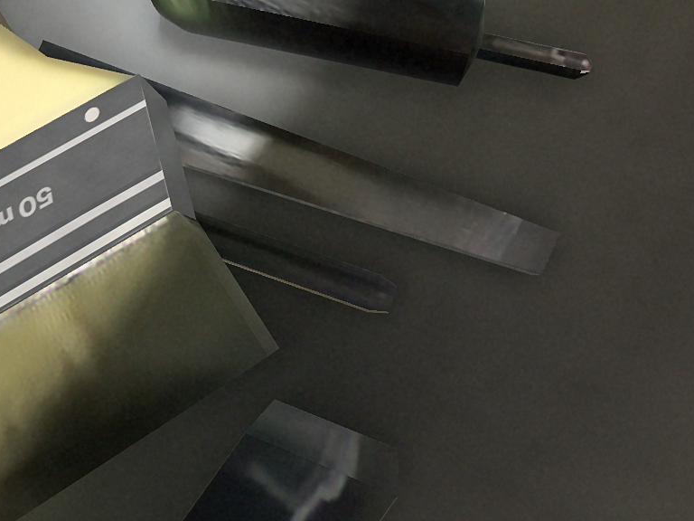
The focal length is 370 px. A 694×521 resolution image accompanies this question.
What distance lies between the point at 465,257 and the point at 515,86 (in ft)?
0.17

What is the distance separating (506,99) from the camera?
0.347ft

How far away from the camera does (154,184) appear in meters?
0.09

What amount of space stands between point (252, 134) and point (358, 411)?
85 mm

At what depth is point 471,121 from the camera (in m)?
0.11

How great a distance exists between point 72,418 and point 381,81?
0.12 metres

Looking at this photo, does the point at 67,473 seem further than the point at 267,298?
No

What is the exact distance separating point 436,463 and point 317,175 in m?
0.09

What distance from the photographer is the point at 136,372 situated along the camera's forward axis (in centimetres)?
8.5

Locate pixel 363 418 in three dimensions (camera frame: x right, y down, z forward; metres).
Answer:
(0.005, 0.046, 0.108)

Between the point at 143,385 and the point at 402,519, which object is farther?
the point at 402,519

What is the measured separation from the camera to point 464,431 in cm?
10.5

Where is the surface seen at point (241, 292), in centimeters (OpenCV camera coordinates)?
(-2.7, 0.8, 9.6)

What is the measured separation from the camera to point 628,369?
100 mm

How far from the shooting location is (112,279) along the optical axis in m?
0.09

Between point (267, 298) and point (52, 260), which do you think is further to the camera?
point (267, 298)

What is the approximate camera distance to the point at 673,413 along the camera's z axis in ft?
0.32

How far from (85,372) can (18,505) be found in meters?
0.03

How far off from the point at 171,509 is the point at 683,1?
20.9cm

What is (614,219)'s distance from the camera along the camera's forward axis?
0.10 m

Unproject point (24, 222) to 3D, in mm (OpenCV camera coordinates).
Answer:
(-75, -9, 88)
